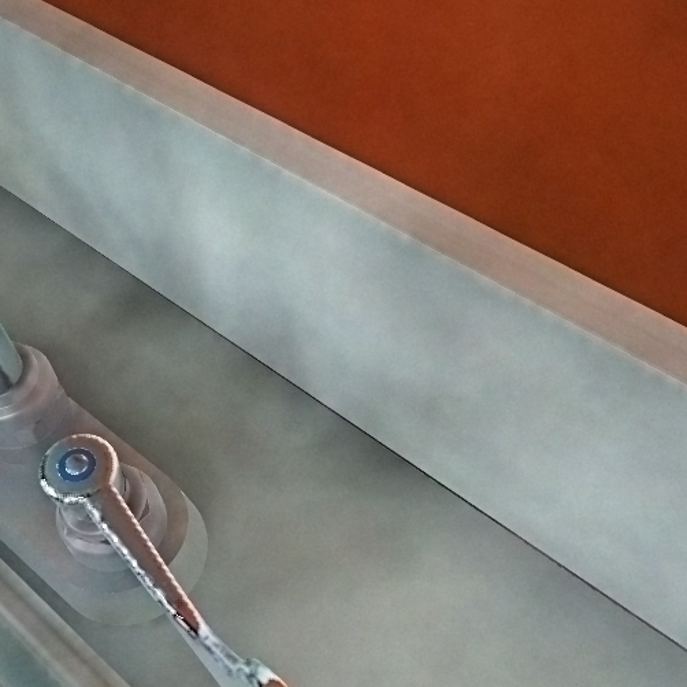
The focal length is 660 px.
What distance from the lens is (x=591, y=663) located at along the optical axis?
21.2 centimetres

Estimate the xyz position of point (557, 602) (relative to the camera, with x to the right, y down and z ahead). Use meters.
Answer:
(0.072, 0.089, 0.224)

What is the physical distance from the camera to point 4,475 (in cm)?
21.2

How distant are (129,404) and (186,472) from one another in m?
0.04

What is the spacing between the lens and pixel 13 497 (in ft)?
0.68

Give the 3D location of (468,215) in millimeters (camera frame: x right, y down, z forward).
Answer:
(33, -34, 185)

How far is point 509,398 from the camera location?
0.636 feet

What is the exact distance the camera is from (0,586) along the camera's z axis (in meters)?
0.21

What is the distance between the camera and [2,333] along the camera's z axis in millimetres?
184

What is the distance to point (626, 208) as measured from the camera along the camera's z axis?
0.16 meters

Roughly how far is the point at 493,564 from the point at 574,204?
0.421 ft

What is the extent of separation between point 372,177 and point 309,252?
31mm

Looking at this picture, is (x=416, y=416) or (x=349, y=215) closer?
(x=349, y=215)

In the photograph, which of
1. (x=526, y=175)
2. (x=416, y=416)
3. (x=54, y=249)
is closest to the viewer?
(x=526, y=175)

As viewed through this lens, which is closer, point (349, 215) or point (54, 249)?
point (349, 215)

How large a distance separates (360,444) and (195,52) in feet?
0.48

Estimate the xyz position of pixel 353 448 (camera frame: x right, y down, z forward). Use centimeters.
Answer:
(0.4, 4.1, 25.5)

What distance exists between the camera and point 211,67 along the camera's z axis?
211 millimetres

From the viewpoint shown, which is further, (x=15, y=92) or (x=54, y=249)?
(x=54, y=249)

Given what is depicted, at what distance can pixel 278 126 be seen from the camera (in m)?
0.20

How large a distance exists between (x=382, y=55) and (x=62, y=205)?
7.58 inches

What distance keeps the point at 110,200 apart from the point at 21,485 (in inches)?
4.80

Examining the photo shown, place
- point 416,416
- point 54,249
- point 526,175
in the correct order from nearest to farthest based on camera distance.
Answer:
1. point 526,175
2. point 416,416
3. point 54,249
